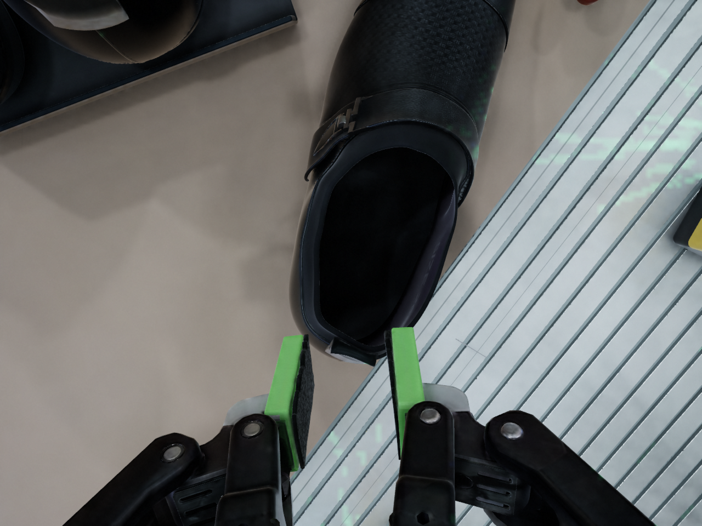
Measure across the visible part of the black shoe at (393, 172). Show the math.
Real span ≈ 8.5 cm
Endpoints: (309, 151), (469, 191)
Apparent span = sqrt((469 - 309)^2 + (191 - 151)^2) = 165 px
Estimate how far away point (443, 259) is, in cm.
22.7
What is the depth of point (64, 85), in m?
0.227
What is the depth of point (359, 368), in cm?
33.0
